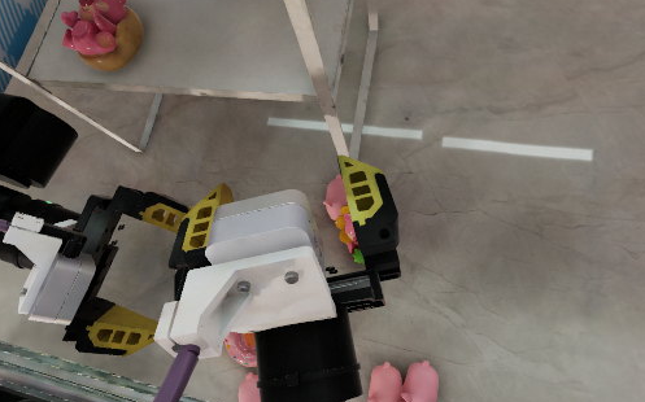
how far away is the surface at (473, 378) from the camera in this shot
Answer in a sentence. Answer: The distance between the lens and the surface at (473, 378) is 34.4 cm.
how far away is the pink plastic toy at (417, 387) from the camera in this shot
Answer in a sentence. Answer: The distance between the lens and the pink plastic toy at (417, 387) is 32.7 cm.
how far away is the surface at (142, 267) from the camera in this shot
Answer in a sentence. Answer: The distance between the lens and the surface at (142, 267) is 43.5 cm.
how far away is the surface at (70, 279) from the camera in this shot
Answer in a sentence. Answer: The distance between the lens and the surface at (70, 279) is 23.3 cm.
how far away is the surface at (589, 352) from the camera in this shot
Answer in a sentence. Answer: The distance between the lens and the surface at (589, 352) is 33.4 cm.
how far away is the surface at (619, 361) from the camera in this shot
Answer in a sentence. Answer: The distance between the lens and the surface at (619, 361) is 32.8 cm.
